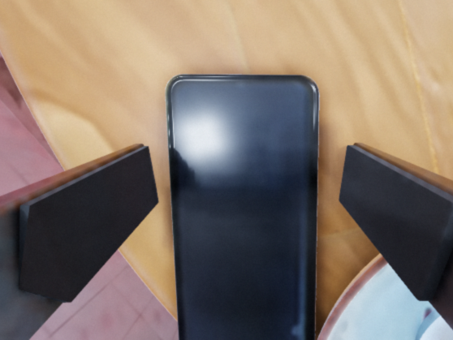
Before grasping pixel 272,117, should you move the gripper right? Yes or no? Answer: Yes.
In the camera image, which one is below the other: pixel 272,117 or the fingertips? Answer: The fingertips.
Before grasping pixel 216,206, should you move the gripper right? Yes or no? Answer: No.
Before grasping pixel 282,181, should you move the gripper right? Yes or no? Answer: Yes.
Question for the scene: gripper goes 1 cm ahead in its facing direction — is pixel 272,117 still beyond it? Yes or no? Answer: Yes.
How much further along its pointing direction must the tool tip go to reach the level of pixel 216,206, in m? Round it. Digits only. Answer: 0.01
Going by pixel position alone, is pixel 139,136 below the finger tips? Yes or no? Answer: No.
